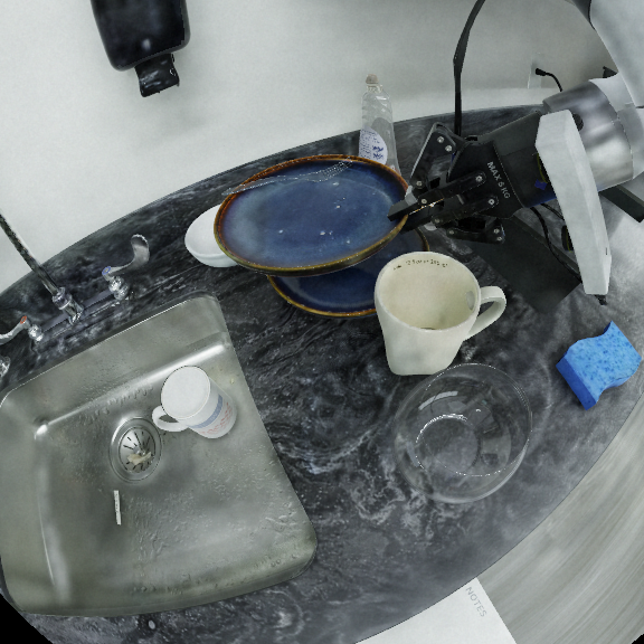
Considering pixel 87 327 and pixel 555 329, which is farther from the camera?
pixel 87 327

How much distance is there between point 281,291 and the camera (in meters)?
0.388

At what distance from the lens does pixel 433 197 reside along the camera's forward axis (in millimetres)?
255

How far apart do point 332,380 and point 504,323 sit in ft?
0.728

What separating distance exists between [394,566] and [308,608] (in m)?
0.088

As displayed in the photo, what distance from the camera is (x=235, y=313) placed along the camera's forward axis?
41.3cm

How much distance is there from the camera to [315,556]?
0.773 ft

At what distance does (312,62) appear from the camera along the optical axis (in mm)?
377

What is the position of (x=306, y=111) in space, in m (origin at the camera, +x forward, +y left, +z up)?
(0.442, 0.030, 0.347)

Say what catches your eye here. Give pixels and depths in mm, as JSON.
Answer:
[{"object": "sink drain strainer", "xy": [143, 454], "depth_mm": 474}, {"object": "blue plate", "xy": [249, 221], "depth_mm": 343}, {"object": "white mug", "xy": [197, 392], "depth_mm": 403}, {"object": "clear cup", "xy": [469, 438], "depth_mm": 275}, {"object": "blue sponge", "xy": [614, 361], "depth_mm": 260}, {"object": "cream mug", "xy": [420, 325], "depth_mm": 352}]

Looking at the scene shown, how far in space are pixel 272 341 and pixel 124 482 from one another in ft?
1.244

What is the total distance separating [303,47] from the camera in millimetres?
353

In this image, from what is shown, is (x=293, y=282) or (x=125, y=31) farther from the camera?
(x=293, y=282)

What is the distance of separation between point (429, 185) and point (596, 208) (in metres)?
0.161

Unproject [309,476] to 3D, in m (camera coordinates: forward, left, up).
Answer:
(0.283, 0.014, -0.150)

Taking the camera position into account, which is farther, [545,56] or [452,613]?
[545,56]

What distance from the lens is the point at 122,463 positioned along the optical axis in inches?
17.80

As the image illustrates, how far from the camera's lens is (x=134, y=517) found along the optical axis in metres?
0.384
